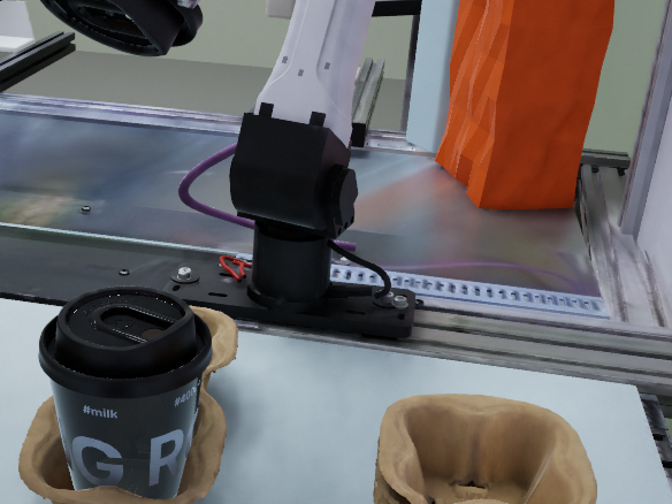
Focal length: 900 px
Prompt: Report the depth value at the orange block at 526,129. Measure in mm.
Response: 941 millimeters.

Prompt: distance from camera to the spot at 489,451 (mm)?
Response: 509 millimeters.

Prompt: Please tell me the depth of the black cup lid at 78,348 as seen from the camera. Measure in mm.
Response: 433 millimeters.

